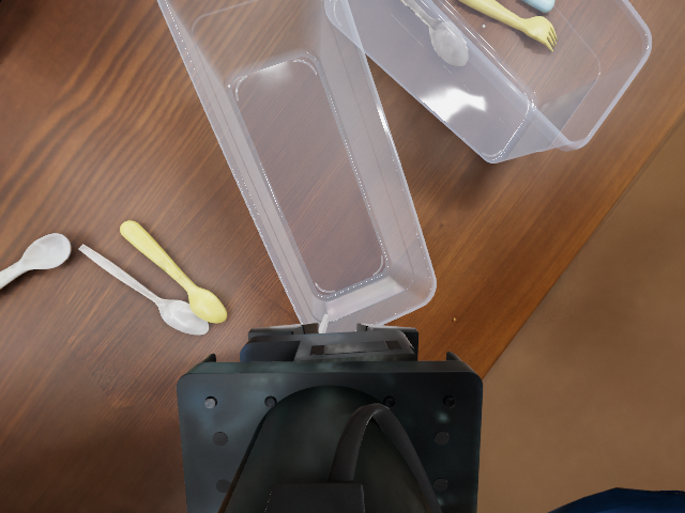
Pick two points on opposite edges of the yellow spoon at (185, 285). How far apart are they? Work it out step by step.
Physical size ~ 15.9 cm
Endpoints: (123, 223), (222, 322)
Size in pixels = sqrt((222 - 123)**2 + (322 - 223)**2) = 140 px
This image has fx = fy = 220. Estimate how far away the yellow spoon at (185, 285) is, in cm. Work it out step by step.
Distance from the camera = focal length * physical size / size in pixels = 220 * 15.9 / 140 = 25.0 cm
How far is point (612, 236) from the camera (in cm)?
31.6
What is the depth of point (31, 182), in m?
0.24
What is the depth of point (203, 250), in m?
0.27
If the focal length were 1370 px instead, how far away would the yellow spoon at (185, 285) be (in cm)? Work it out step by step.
Distance from the camera = focal length * physical size / size in pixels = 1370 * 15.9 / 140 = 155.6 cm
